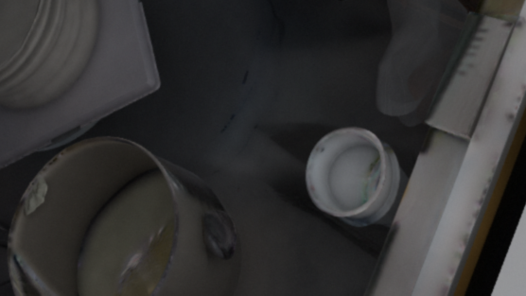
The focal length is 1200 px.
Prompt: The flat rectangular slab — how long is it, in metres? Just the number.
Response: 0.12

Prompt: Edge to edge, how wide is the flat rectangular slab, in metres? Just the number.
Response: 0.05

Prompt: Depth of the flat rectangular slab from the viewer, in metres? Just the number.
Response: 1.13

